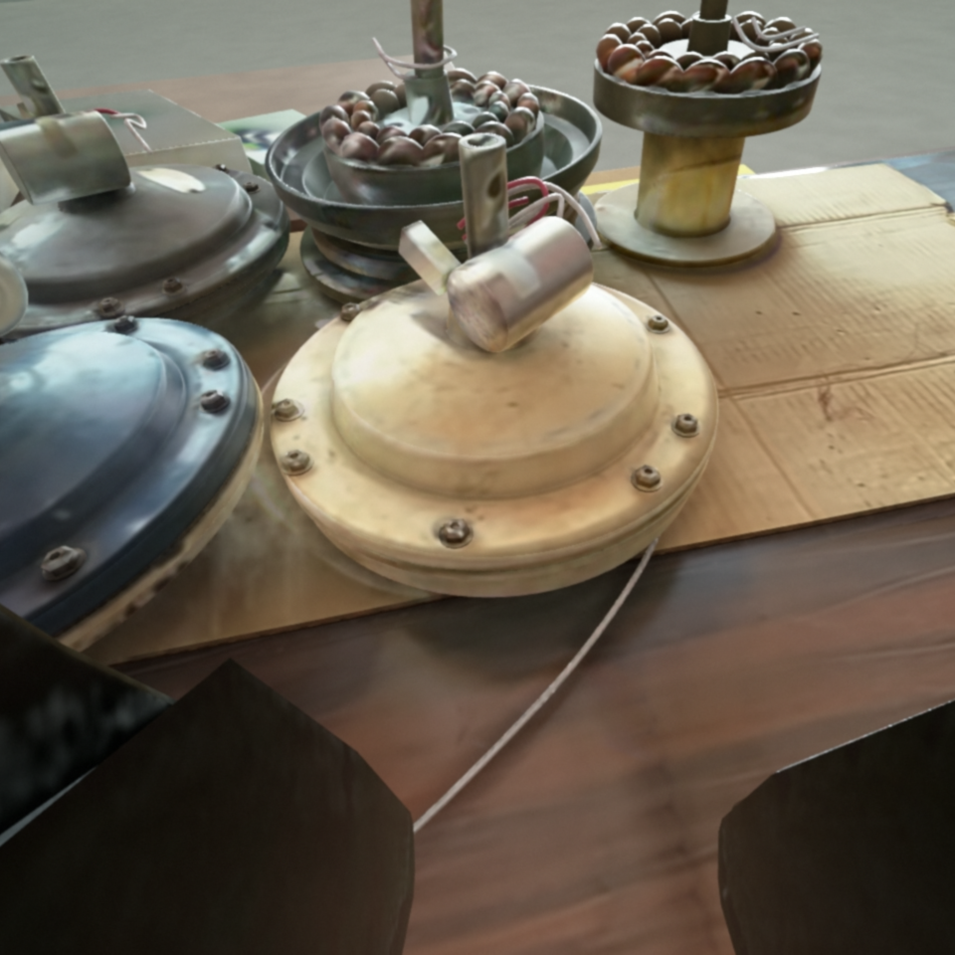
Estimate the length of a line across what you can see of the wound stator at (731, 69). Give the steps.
Actual span ≈ 13.1 cm
Edge pixels: (593, 69), (821, 69)
Span in pixels = 821 - 593 = 228 px
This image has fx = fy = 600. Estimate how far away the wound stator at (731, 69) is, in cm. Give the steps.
Depth = focal length * actual span / span in pixels = 600 * 13.1 / 228 = 34.5 cm
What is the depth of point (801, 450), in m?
0.282
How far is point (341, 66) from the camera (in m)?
0.748
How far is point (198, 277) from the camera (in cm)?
31.0
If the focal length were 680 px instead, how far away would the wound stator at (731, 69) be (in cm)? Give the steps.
Depth = focal length * actual span / span in pixels = 680 * 13.1 / 228 = 39.1 cm
